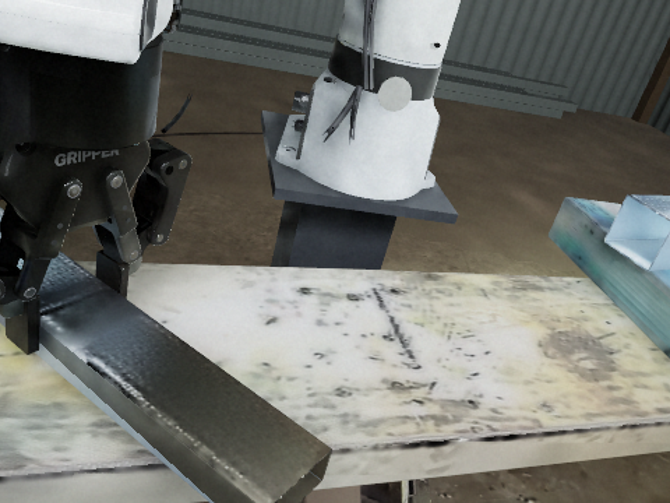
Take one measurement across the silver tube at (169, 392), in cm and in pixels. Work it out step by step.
Real size ~ 5.5 cm
Opposite edges: (135, 440), (199, 352)
Apparent size = sqrt((199 - 135)**2 + (440 - 352)**2) = 109 px
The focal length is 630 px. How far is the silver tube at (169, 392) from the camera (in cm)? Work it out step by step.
Depth = focal length * real size / apparent size = 630 * 5.5 / 109 = 31.8 cm
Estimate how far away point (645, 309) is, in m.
0.556
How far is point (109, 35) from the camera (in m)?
0.210
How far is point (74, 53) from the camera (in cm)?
21.2
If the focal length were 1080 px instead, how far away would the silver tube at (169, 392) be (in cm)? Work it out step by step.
Depth = focal length * real size / apparent size = 1080 * 5.5 / 109 = 54.5 cm
